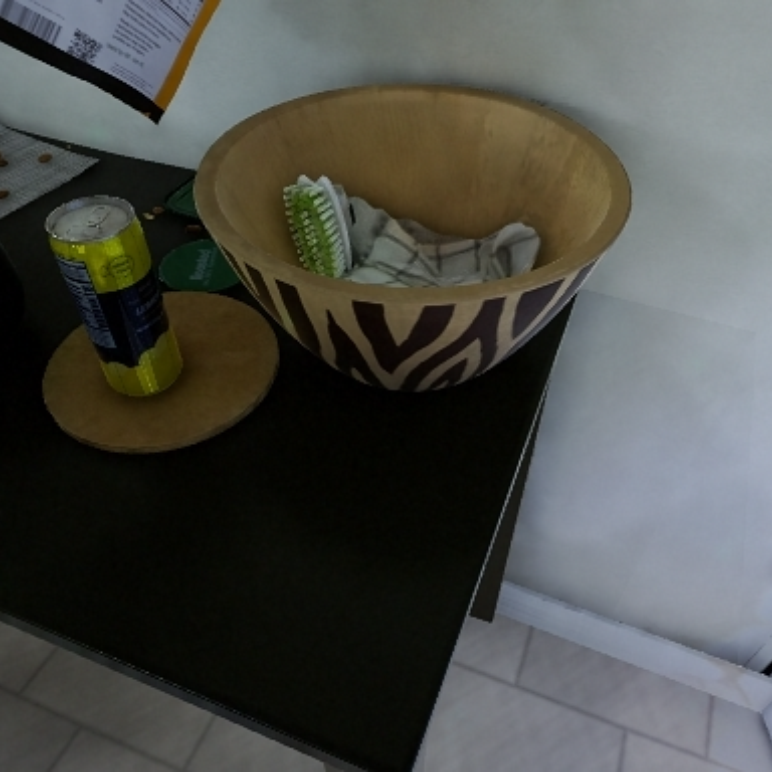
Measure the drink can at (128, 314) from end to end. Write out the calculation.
Real size ≈ 14.7 cm
Endpoints: (80, 199), (160, 391)
Size in pixels = √((160 − 80)² + (391 − 199)²) = 208 px
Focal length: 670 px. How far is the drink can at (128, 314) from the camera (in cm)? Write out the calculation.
Distance = focal length × real size / size in pixels = 670 × 14.7 / 208 = 47.4 cm
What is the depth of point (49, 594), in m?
0.414
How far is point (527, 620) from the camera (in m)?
1.172
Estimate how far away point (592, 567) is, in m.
1.017
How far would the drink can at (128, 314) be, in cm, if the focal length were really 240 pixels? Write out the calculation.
Distance = focal length × real size / size in pixels = 240 × 14.7 / 208 = 17.0 cm
